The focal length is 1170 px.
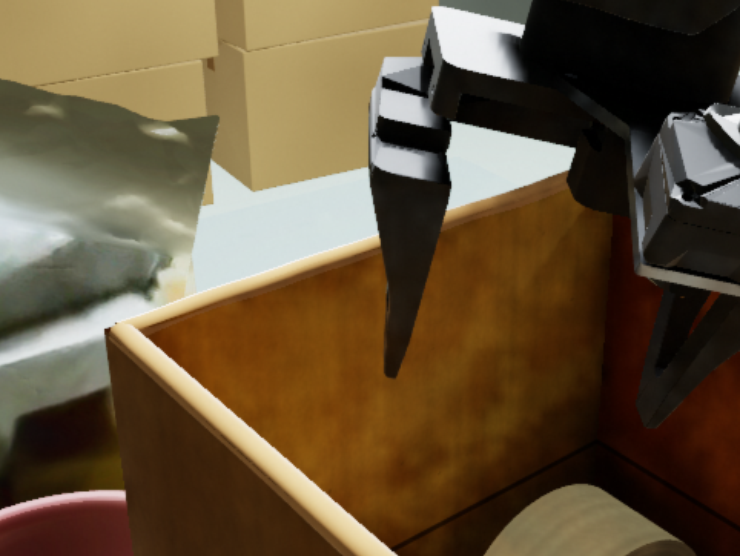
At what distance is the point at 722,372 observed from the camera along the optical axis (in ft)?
1.50

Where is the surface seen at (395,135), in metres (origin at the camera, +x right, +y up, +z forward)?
(0.007, 0.037, 0.303)

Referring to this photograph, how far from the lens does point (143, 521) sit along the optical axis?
0.38 metres

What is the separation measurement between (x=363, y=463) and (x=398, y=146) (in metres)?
0.17

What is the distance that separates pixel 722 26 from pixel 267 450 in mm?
152

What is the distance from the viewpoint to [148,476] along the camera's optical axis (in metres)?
0.36

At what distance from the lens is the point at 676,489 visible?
496 millimetres

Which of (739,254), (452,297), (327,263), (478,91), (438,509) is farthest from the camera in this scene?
(438,509)

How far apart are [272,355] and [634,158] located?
18.0 centimetres

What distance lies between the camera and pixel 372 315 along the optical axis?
0.41m

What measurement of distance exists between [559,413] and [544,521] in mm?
55

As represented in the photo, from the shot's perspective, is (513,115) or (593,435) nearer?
(513,115)

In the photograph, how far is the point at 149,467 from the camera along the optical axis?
356 mm

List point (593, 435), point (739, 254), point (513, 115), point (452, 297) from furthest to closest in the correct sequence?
point (593, 435) → point (452, 297) → point (513, 115) → point (739, 254)

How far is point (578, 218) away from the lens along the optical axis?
0.47 m

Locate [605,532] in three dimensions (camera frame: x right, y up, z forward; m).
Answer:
(0.092, -0.099, 0.459)

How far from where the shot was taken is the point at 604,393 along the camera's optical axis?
0.52m

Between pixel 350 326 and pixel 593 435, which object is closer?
pixel 350 326

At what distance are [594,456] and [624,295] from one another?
0.284ft

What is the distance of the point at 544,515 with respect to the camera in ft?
1.54

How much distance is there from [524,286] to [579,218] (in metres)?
0.04

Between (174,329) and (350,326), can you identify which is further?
(350,326)

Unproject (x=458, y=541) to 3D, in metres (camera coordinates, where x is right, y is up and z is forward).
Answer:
(0.037, -0.110, 0.491)
